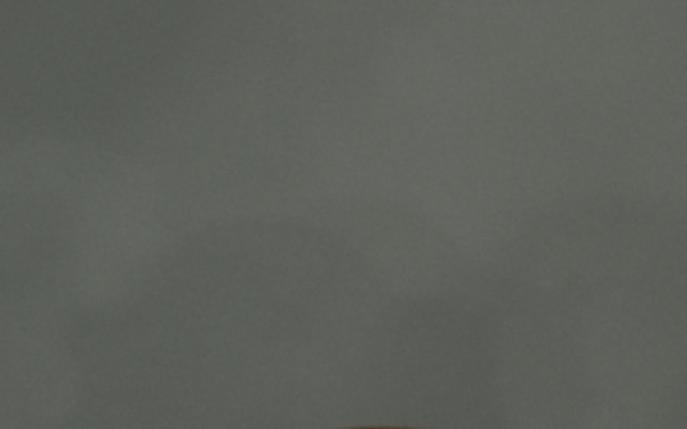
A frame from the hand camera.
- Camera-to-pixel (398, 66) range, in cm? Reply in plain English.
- Looks like 30.8 centimetres.
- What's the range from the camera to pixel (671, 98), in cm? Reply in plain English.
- Maybe 31.2 centimetres.
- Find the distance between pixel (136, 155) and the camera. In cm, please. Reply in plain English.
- The depth is 29.5 centimetres.
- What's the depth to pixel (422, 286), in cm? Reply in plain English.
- Depth: 29.1 centimetres.
